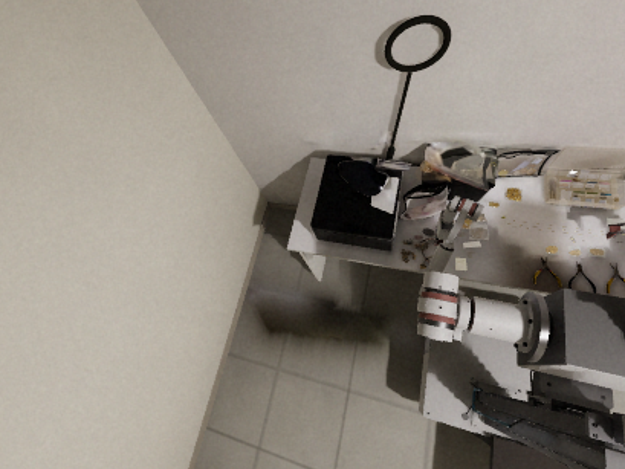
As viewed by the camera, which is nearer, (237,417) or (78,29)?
(78,29)

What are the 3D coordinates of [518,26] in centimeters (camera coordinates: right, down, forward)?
(56.7, -58.0, 95.5)

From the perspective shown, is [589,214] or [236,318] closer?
[589,214]

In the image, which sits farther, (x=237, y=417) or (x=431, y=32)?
(x=237, y=417)

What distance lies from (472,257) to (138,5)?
5.250 feet

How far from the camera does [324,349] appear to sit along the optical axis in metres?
2.108

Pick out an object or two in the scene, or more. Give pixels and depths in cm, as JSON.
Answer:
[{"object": "clear pouch", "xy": [532, 159], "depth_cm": 141.4}, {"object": "black box", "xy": [346, 207], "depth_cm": 143.5}, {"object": "clear bag", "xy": [466, 171], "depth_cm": 136.0}]

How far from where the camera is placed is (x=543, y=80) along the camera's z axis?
110.1 centimetres

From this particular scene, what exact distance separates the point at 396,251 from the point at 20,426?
1.452m

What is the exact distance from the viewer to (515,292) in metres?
2.056

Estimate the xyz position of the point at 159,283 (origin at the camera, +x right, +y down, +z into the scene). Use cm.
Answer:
(-69.3, 21.9, 141.9)

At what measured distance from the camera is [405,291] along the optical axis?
2159mm

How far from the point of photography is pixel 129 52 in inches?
42.35

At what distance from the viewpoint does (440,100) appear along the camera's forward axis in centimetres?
125.0

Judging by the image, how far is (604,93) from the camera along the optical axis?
111.1 centimetres

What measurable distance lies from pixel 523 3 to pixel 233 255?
1.750 meters

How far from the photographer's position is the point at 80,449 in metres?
1.134

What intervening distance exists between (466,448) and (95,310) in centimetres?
191.6
